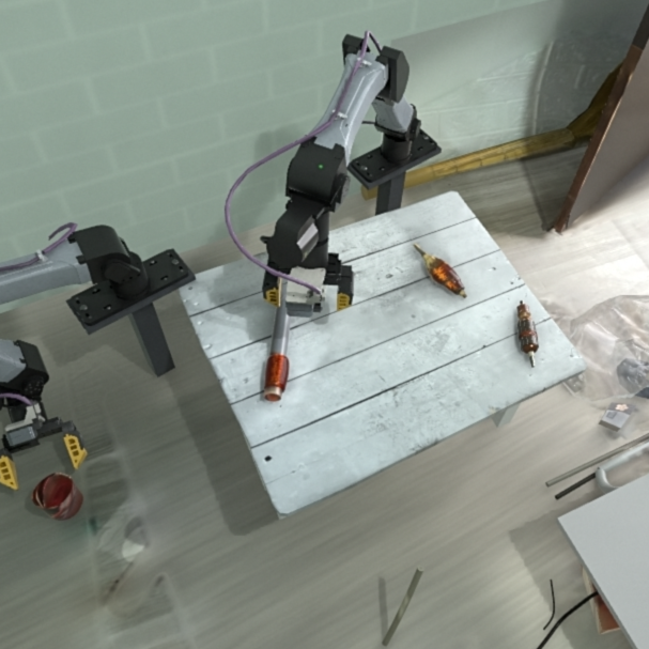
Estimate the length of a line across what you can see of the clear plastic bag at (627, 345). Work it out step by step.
True size ≈ 24.0 cm
Endpoints: (617, 296), (637, 392)
Size in the image = √((637 - 617)² + (392 - 296)²) = 98 px
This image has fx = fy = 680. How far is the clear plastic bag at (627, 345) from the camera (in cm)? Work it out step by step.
Depth = focal length × true size / size in the image = 680 × 24.0 / 98 = 166.5 cm
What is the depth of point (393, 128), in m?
1.343
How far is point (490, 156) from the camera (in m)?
1.941
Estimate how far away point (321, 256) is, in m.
1.061
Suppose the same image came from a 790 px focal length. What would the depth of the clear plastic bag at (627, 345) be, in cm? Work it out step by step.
Depth = focal length × true size / size in the image = 790 × 24.0 / 98 = 193.5 cm
